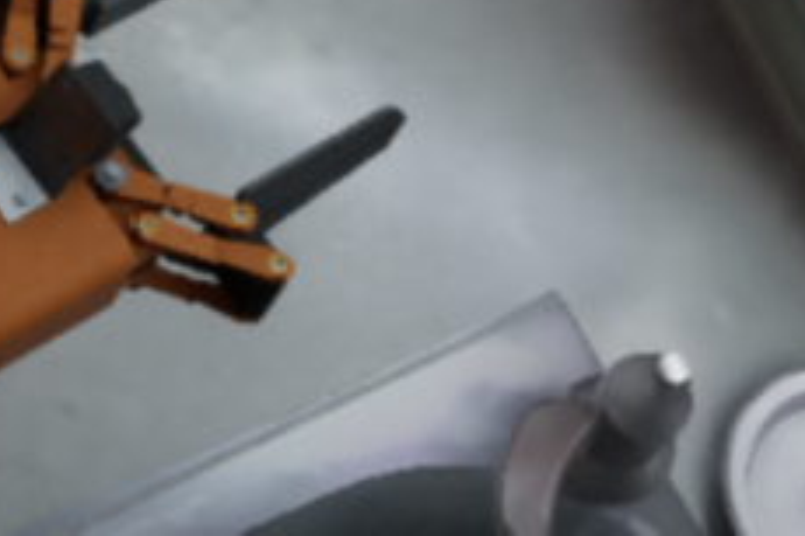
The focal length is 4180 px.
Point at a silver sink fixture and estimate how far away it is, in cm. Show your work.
Location: (579, 446)
Opposite edges: (561, 392), (621, 504)
Apparent span = √((621 − 561)² + (504 − 392)²) = 127 px
Real span ≈ 4.1 cm
Depth = focal length × real span / apparent span = 4180 × 4.1 / 127 = 134.9 cm
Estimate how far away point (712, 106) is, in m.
1.457
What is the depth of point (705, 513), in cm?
139.1
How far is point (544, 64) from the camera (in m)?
1.458
